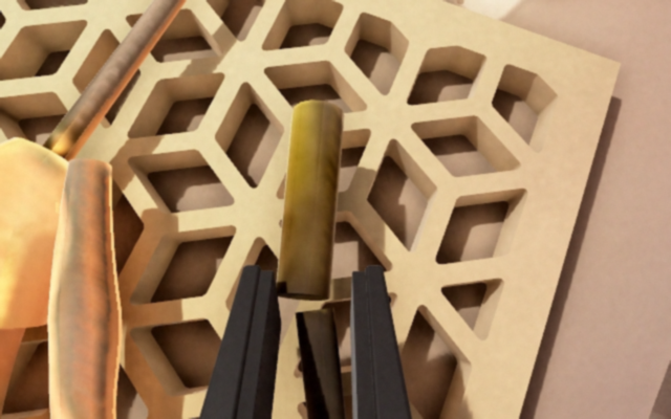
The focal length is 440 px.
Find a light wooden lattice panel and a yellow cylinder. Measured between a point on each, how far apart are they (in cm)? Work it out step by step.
Light wooden lattice panel: at (459, 44), depth: about 15.9 cm
Yellow cylinder: at (323, 128), depth: about 11.7 cm
Difference in the image plane: about 6.2 cm
Depth difference = 15.9 - 11.7 = 4.2 cm
Straight-line distance = sqrt(difference in the image plane^2 + depth difference^2) = sqrt(6.2^2 + 4.2^2) = 7.5 cm
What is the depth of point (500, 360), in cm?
13.3
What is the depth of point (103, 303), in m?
0.111
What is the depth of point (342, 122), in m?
0.124
